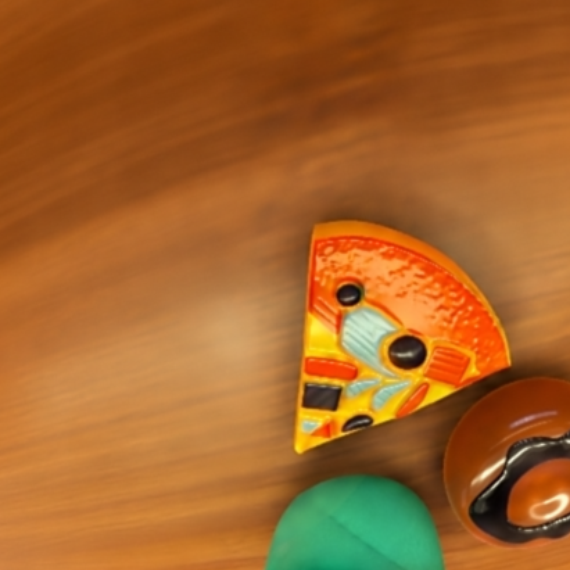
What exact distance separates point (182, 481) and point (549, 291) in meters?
0.139

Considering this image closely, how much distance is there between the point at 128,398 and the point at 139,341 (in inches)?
0.87

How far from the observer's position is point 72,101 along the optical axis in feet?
0.443

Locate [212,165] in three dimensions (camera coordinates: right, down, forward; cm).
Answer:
(-1.9, -3.2, 14.0)

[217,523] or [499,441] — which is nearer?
[499,441]

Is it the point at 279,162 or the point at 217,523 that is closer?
the point at 279,162

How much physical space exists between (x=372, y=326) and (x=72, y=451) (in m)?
0.119

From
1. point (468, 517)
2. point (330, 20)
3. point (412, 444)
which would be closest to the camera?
point (330, 20)

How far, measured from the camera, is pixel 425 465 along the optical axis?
16.8cm

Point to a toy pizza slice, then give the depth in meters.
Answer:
[382, 279], 0.131 meters

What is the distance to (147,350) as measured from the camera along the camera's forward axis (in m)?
0.160

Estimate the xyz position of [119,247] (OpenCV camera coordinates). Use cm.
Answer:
(-4.7, -1.2, 14.9)

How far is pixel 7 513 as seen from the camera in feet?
0.628

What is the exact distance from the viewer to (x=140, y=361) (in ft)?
0.529

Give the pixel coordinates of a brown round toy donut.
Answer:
(508,484)

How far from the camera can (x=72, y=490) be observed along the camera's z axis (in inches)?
7.20

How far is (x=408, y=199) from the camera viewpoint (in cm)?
13.9

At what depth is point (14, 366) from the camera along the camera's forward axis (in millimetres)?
165

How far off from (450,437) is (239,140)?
0.371 ft
